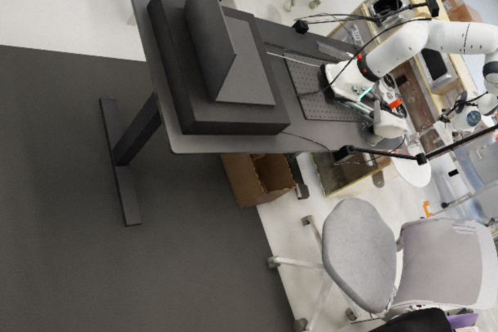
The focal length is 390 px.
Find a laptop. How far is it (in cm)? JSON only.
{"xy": [227, 44], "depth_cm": 97.8}
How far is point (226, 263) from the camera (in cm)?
187.3
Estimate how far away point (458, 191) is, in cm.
380.7
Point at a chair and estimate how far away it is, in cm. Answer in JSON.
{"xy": [469, 263], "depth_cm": 171.0}
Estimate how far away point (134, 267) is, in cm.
159.6
